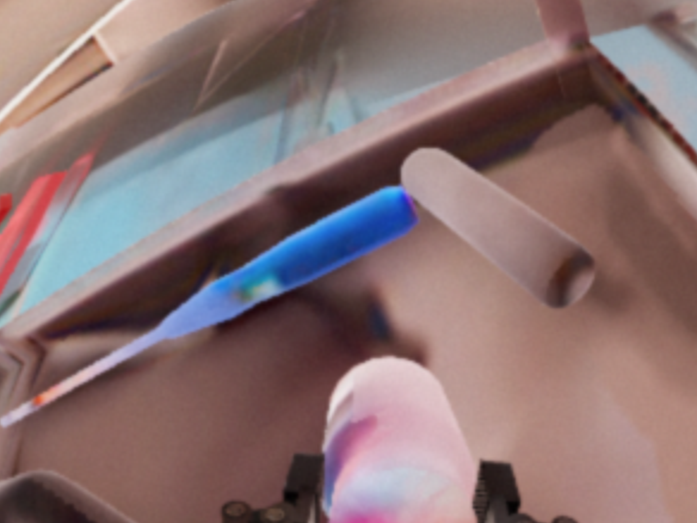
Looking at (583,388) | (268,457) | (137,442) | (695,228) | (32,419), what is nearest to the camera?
(583,388)

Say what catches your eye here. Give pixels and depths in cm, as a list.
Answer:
- blue screwdriver (380,208): 35.1 cm
- grey-brown cylinder (514,235): 28.6 cm

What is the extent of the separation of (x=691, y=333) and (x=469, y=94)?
0.209 metres

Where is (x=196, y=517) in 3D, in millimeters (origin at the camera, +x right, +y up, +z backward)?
(-85, -138, -310)

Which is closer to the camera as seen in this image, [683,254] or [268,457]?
[683,254]

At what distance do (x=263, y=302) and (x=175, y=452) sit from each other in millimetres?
110

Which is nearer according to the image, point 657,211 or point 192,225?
point 657,211

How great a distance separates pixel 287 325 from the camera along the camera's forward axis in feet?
1.207

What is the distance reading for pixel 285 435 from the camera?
317mm

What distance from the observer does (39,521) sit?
20.2 cm

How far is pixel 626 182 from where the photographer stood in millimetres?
316

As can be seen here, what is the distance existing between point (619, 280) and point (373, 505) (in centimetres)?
19.2

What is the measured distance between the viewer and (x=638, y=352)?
0.254 m

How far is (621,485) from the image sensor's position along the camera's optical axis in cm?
22.1

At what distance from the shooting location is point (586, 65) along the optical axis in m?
0.354

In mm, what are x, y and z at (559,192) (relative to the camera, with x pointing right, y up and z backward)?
(119, 41, -334)

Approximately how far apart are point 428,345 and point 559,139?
0.157 metres

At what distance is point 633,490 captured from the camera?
217 mm
